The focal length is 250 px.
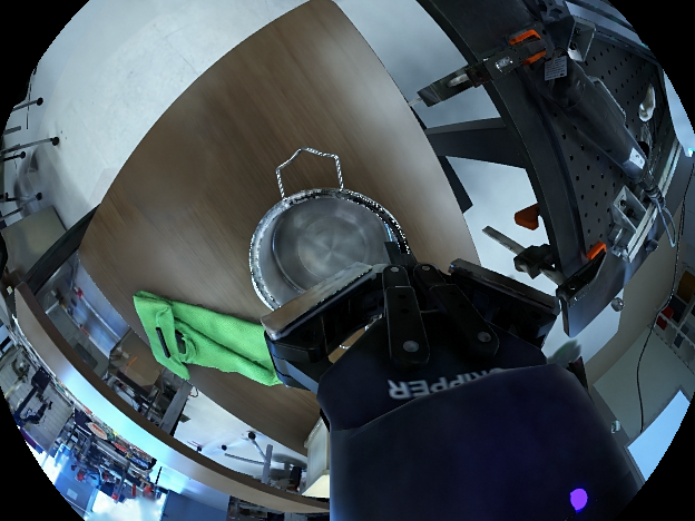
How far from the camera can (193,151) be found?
0.187 m

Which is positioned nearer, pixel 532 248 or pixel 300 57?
pixel 300 57

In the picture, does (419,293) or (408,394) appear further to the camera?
(419,293)

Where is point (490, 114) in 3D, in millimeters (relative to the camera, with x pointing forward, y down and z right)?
(775, -577, 561)

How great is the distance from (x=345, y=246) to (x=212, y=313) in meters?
0.181

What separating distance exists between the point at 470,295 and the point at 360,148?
0.142 meters

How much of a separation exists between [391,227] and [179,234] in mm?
211

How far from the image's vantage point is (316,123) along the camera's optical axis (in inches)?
7.26

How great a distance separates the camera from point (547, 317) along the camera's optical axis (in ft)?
0.266

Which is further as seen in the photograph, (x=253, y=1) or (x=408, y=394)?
(x=253, y=1)

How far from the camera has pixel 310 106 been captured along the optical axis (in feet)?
0.583

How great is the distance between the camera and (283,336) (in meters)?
0.085

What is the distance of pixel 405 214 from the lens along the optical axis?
0.220m

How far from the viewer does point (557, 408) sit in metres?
0.028

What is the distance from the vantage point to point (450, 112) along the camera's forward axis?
0.782 metres

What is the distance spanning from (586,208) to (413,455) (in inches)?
13.04

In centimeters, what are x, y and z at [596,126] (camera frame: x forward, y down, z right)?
(12.3, -11.9, 21.8)
